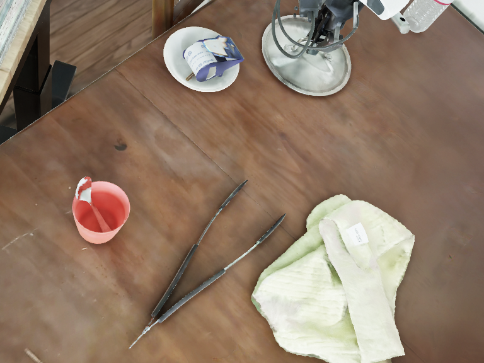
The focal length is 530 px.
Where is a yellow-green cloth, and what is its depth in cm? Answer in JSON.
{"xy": [324, 276], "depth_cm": 81.1}
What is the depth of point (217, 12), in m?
1.027
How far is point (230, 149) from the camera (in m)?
0.912
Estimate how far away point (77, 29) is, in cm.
181.3
